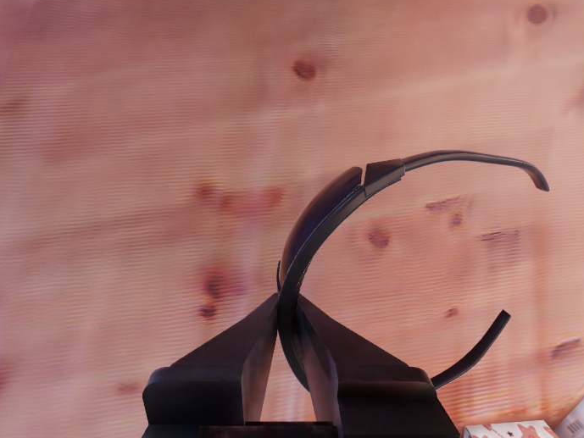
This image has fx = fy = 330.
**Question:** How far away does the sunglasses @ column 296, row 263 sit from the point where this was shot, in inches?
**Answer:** 5.5

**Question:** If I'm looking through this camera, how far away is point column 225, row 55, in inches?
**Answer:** 8.2

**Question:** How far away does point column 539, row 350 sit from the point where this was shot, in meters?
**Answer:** 0.351

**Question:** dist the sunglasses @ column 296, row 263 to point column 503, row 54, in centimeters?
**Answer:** 21.3

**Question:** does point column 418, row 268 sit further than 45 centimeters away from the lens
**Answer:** no

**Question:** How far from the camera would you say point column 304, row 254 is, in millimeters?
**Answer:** 138

